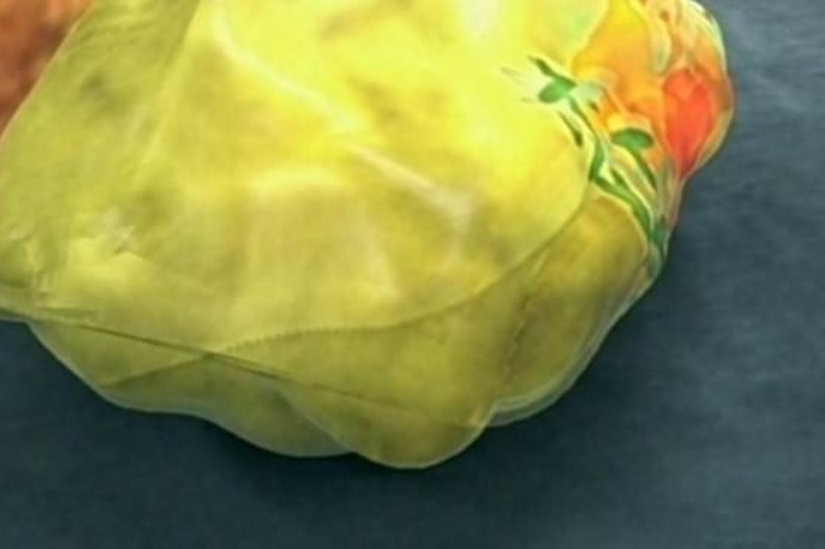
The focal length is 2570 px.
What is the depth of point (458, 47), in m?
0.296
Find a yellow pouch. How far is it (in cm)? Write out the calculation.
Location: (442, 231)
Edges: (67, 34), (634, 302)
Size in pixels = sqrt((634 - 67)**2 + (302 - 34)**2) = 627 px
Actual size ~ 7.1 cm
Distance = focal length * actual size / size in pixels = 2570 * 7.1 / 627 = 29.1 cm
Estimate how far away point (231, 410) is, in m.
0.278
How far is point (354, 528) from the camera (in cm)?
28.6
